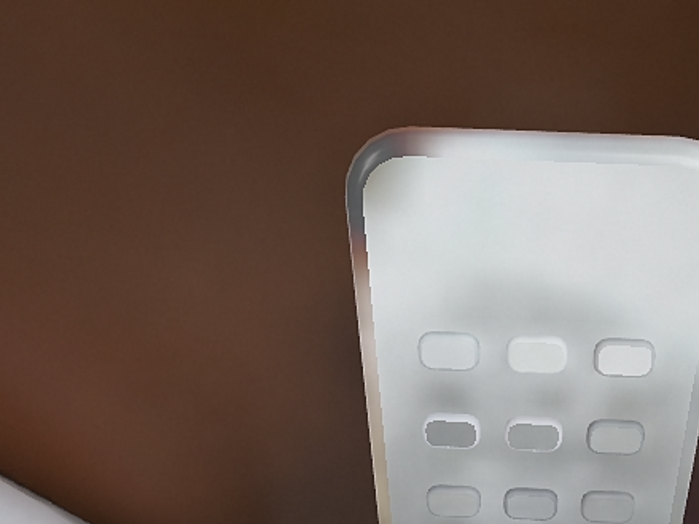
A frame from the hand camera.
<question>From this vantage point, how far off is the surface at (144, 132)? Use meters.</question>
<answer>0.184</answer>
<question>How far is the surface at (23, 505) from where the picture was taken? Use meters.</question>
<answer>0.222</answer>
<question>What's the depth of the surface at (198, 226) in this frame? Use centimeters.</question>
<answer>18.8</answer>
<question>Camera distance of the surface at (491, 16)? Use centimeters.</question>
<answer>14.8</answer>
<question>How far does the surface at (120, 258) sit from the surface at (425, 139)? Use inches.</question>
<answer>5.5</answer>
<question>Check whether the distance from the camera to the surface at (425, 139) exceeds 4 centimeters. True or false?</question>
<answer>true</answer>
